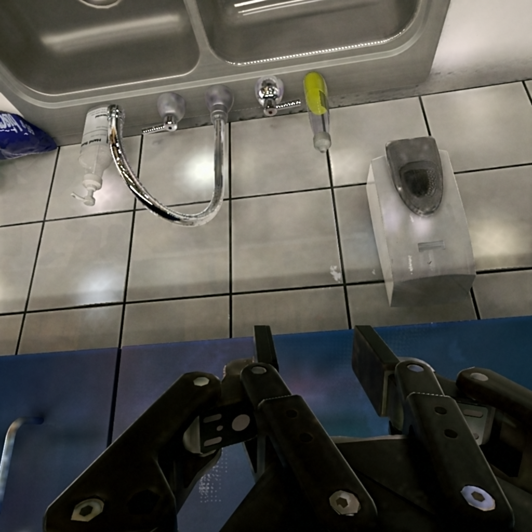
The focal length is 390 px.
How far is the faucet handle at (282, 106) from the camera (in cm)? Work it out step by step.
Actual span ≈ 5.9 cm
Endpoints: (263, 107), (294, 106)
Apparent span = √((294 - 263)² + (107 - 106)²) = 31 px
Distance = focal length × actual span / apparent span = 390 × 5.9 / 31 = 74.2 cm
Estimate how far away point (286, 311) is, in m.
0.667
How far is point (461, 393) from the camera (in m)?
0.123
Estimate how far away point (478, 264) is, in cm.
65.1
